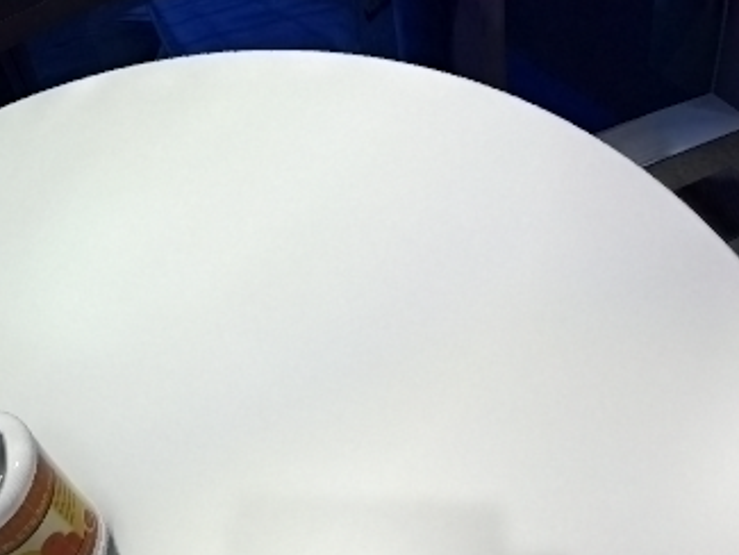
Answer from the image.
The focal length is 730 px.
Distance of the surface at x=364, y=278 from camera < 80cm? yes
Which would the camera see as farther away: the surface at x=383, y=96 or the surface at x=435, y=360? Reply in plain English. The more distant is the surface at x=383, y=96.
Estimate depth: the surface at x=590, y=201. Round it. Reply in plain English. 40cm.
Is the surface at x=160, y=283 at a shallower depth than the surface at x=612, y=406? no
